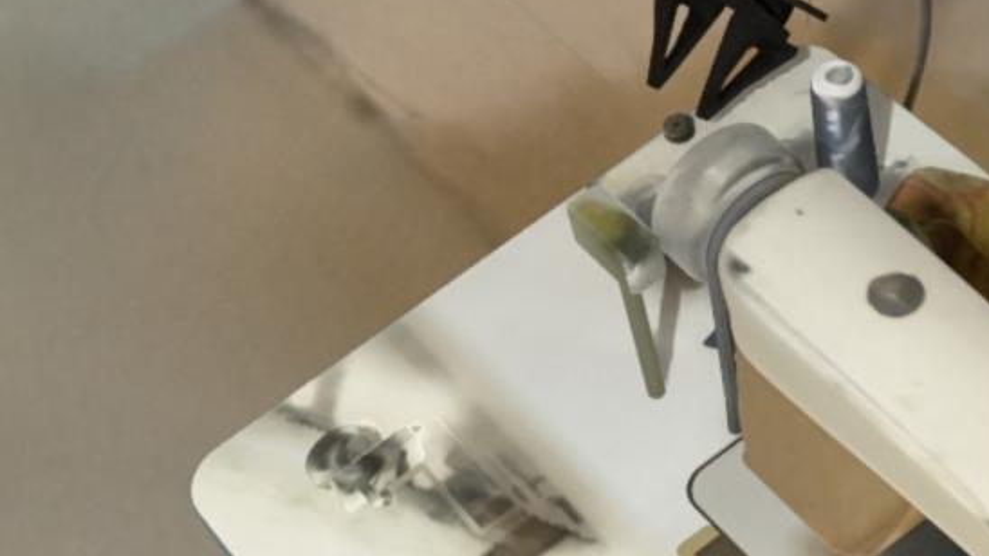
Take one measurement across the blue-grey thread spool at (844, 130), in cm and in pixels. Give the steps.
Real size ≈ 3.7 cm
Edge pixels: (814, 135), (871, 127)
Apparent size = √((871 − 814)² + (135 − 127)²) = 58 px
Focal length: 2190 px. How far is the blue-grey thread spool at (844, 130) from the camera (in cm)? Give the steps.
Distance from the camera = focal length × real size ÷ apparent size = 2190 × 3.7 ÷ 58 = 139.7 cm
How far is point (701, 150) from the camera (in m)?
1.224
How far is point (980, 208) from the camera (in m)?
1.396
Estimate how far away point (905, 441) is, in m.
1.088
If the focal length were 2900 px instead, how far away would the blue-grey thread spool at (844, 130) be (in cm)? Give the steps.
Distance from the camera = focal length × real size ÷ apparent size = 2900 × 3.7 ÷ 58 = 185.0 cm
